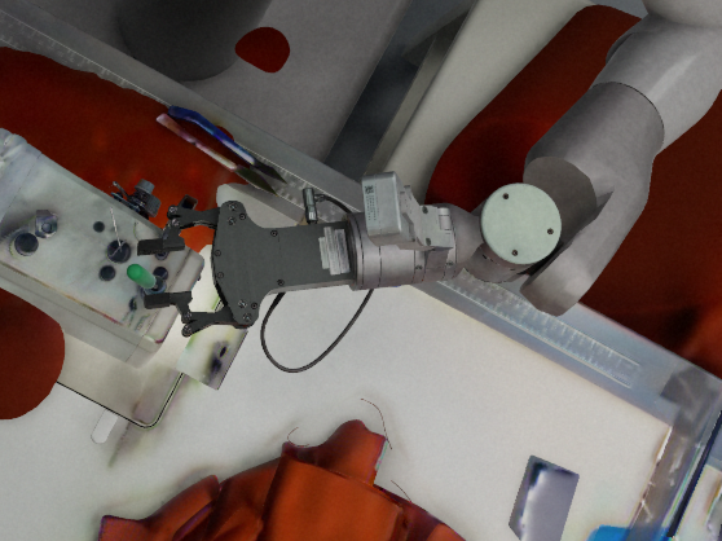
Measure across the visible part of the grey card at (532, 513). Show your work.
Actual size ≈ 5.1 cm
Edges: (513, 507), (565, 523)
Apparent size = √((565 − 513)² + (523 − 507)²) = 54 px
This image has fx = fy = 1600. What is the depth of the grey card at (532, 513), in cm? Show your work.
Distance = focal length × actual size ÷ apparent size = 1600 × 5.1 ÷ 54 = 151.1 cm
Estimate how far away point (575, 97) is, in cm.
179.0
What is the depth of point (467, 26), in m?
1.85
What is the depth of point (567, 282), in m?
1.15
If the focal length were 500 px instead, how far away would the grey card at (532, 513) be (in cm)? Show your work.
Distance = focal length × actual size ÷ apparent size = 500 × 5.1 ÷ 54 = 47.2 cm
